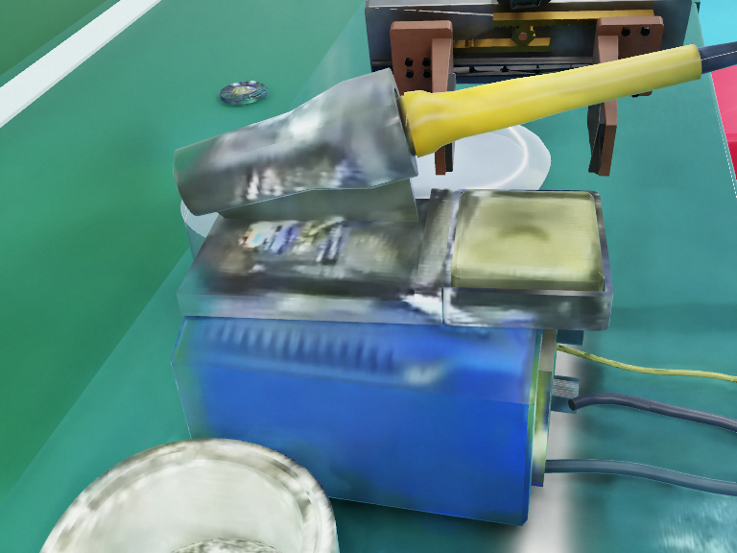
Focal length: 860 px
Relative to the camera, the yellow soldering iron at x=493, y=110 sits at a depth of 30.6 centimeters.
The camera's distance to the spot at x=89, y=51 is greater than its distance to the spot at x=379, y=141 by 53.4 centimeters.
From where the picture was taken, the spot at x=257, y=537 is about 34.9 centimeters away.
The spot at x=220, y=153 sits 31.4 centimeters from the camera.
